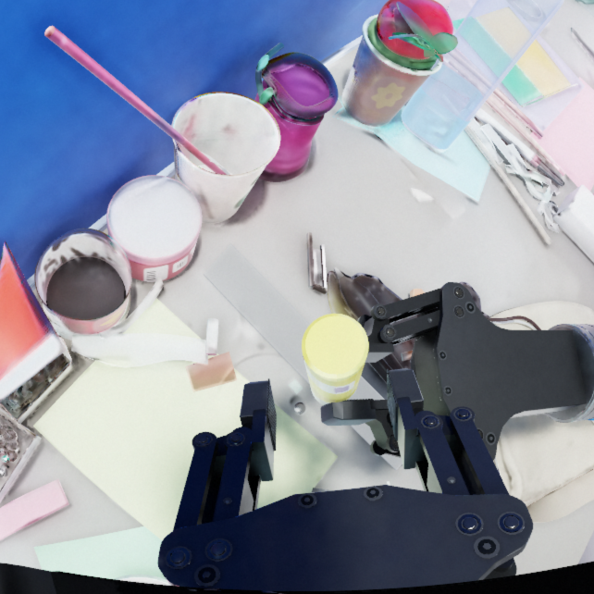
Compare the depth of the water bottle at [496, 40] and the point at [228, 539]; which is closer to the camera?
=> The point at [228, 539]
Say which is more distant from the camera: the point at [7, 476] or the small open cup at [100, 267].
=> The small open cup at [100, 267]
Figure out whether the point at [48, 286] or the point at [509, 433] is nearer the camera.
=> The point at [48, 286]
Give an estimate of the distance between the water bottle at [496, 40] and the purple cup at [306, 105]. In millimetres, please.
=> 174 mm
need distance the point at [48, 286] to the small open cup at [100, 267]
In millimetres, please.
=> 40 mm
